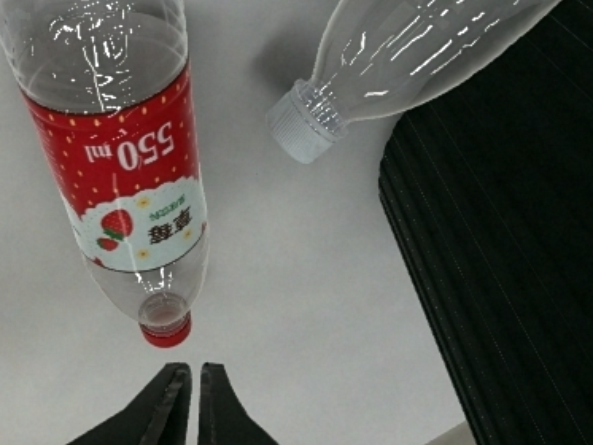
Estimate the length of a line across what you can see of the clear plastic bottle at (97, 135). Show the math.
Real size ≈ 6.0 cm
Edges: (44, 153), (193, 104)
Apparent size = √((193 - 44)² + (153 - 104)²) = 157 px
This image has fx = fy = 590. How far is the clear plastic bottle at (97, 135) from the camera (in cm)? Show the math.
Distance = focal length × real size / apparent size = 590 × 6.0 / 157 = 22.5 cm
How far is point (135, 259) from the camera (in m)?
0.26
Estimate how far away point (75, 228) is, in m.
0.26
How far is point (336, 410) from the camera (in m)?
0.61
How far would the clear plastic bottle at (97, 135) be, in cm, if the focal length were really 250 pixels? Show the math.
Distance = focal length × real size / apparent size = 250 × 6.0 / 157 = 9.6 cm
